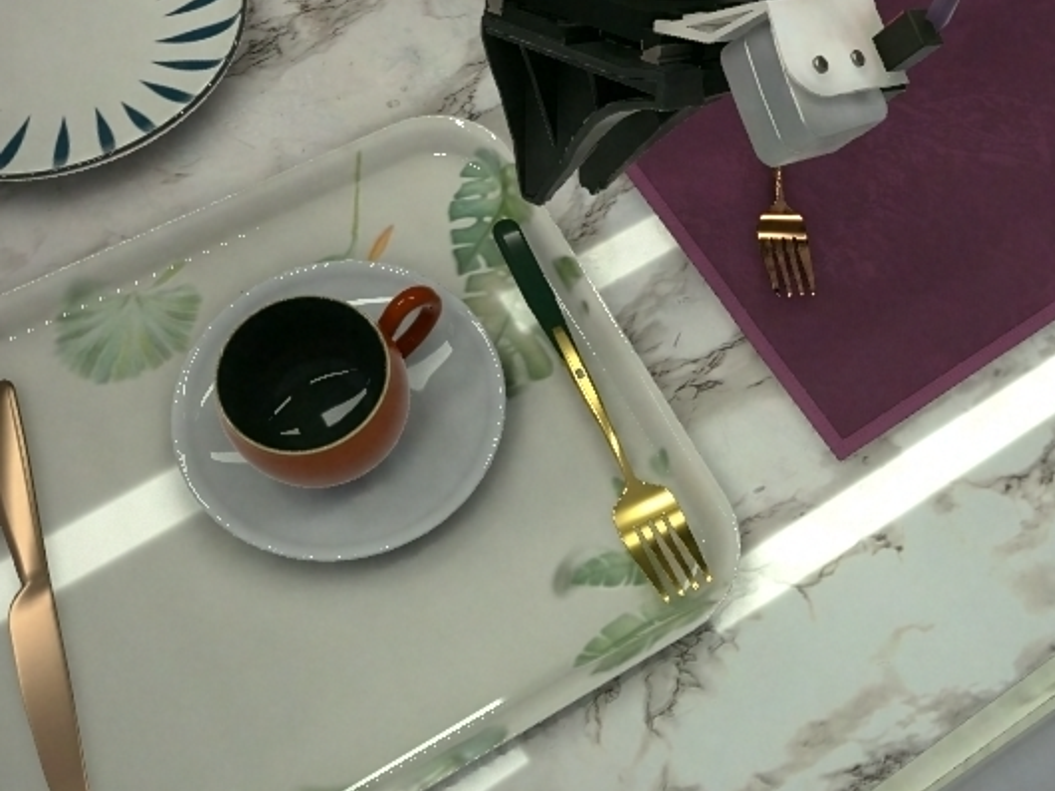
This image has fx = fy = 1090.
**Question:** How wide do my fingers need to spread to hold the orange-red cup in centimeters? Leave out the unit.
**Answer:** 8

**Question:** How much distance separates the camera from the copper fork at pixel (767,228) in centimeters? Leave out the unit.
**Answer:** 59

**Question:** Please compute the straight-line distance between the copper fork at pixel (767,228) and the gold fork at pixel (518,254). I need it in centimeters. Leave out the unit.
**Answer:** 13

**Question:** What's the depth to the orange-red cup in centimeters? Leave out the unit.
**Answer:** 52

